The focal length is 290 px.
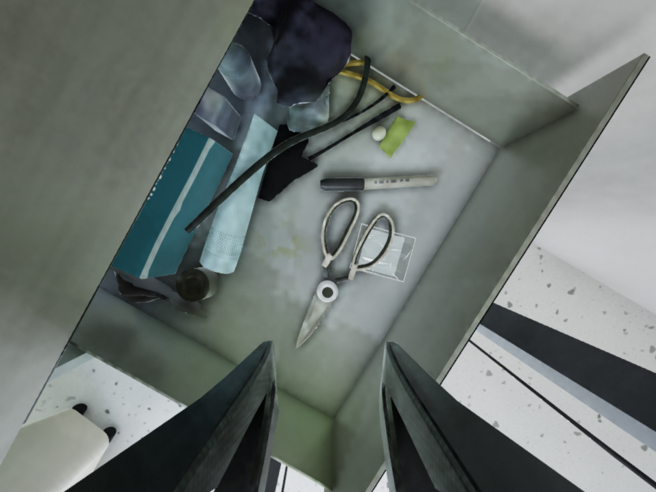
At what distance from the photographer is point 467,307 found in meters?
0.212

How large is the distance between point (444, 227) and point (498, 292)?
14.8cm

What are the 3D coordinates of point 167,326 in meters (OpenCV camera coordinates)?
(-0.184, 0.093, 0.337)

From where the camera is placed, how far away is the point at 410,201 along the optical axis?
33.1 cm

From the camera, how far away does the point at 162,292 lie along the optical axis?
314 millimetres

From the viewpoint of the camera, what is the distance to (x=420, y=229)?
0.332m

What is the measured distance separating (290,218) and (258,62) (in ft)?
0.569

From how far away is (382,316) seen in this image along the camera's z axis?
1.104ft

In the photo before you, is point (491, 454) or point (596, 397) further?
point (596, 397)

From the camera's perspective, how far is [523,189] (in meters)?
0.230

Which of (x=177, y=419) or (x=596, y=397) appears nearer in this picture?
(x=177, y=419)

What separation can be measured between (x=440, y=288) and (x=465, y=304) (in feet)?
0.180

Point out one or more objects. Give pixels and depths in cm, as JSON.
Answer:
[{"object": "scissors", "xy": [312, 321], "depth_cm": 32.5}, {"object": "black cable", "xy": [286, 143], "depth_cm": 28.8}, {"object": "dark pouch", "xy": [297, 25], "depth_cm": 28.0}]

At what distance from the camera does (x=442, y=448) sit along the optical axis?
0.151 feet

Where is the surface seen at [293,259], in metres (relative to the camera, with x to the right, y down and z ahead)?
(-0.040, 0.016, 0.334)

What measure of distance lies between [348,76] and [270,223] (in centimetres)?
18.3

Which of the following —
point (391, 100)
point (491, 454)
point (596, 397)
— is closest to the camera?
point (491, 454)

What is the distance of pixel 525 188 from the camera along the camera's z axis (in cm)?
22.8
